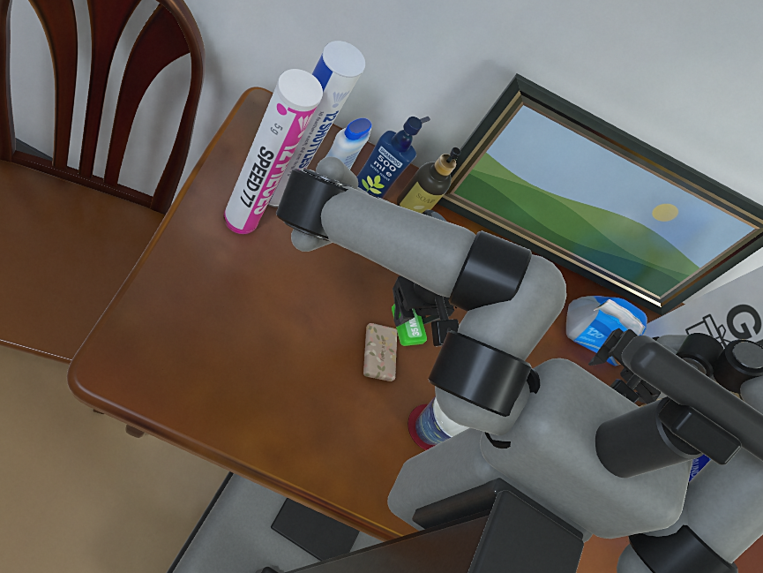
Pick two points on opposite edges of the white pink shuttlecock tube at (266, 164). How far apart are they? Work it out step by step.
Real size ≈ 6.6 cm
Edge pixels: (247, 156), (283, 172)
Size in the image = √((283 - 247)² + (172 - 156)²) = 39 px
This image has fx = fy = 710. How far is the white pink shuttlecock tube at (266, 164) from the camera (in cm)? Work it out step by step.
Distance from the camera = focal length × real size / size in the image = 710 × 6.6 / 39 = 120.2 cm
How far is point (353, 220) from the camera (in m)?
0.795
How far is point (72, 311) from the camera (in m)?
1.519
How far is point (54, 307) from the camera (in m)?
1.509
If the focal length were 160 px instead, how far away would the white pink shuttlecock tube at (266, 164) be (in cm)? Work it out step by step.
Distance from the camera = focal length × real size / size in the image = 160 × 6.6 / 39 = 27.1 cm
